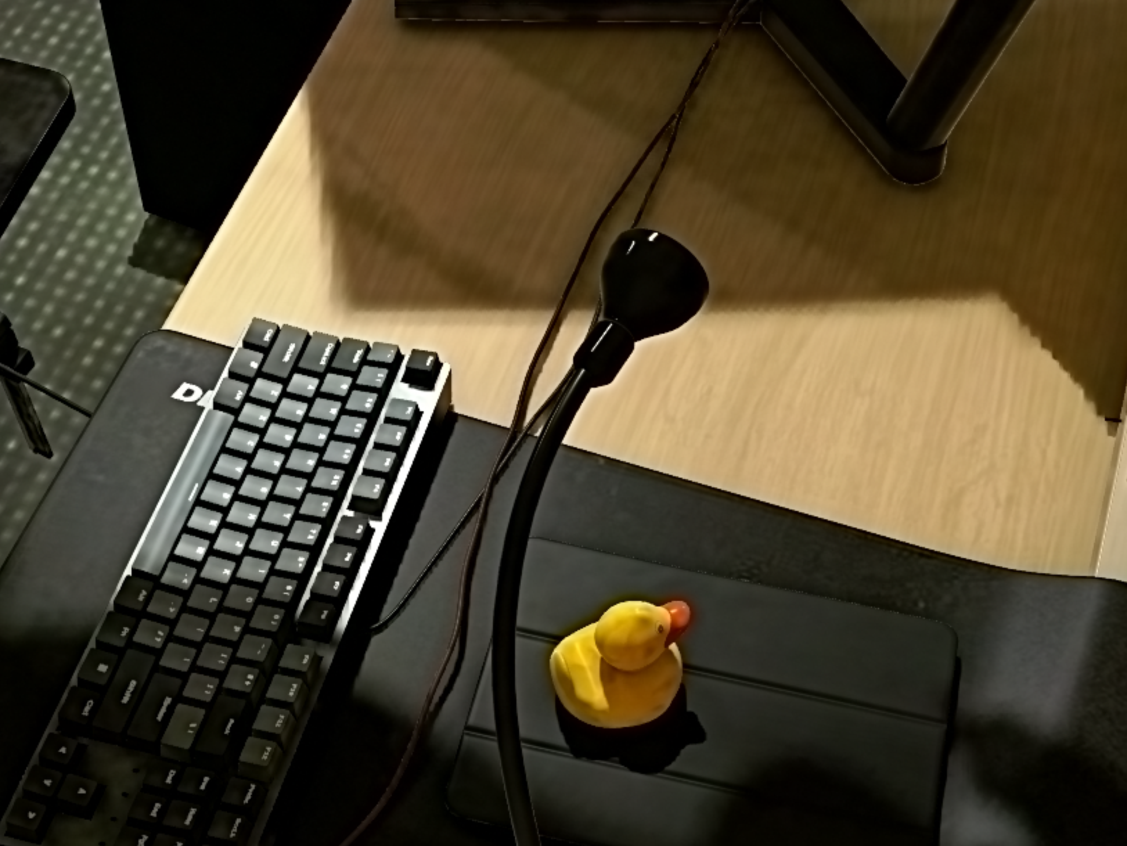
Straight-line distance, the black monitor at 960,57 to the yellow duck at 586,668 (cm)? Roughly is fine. 45 centimetres
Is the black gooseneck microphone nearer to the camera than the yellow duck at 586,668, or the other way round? the black gooseneck microphone
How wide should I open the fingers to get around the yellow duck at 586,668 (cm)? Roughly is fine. 7 centimetres
